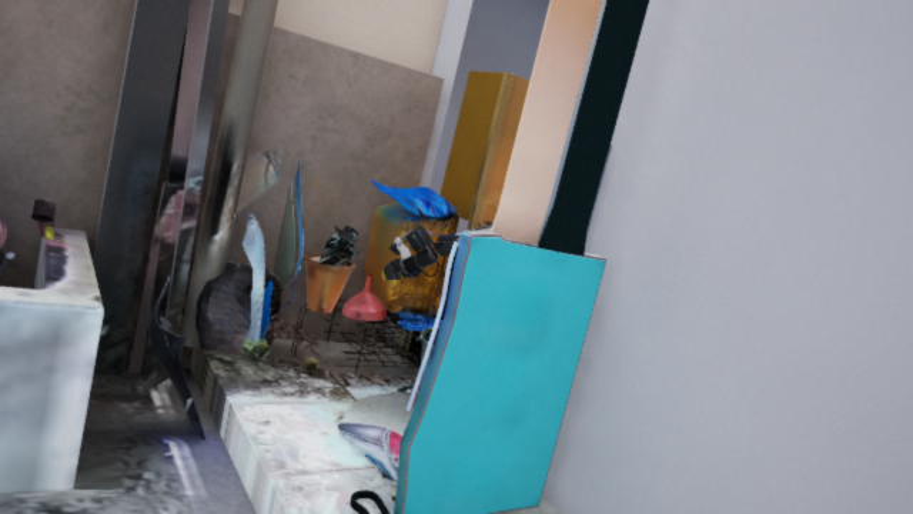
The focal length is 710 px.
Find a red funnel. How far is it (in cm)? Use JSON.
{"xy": [364, 300], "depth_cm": 244.7}
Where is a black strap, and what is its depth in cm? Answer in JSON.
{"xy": [371, 494], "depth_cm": 168.9}
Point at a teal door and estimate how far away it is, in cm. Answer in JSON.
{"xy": [501, 347], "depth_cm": 162.8}
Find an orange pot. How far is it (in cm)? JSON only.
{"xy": [331, 280], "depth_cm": 244.2}
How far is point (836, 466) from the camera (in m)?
1.278
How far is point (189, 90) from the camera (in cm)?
220.8
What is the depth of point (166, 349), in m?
1.856
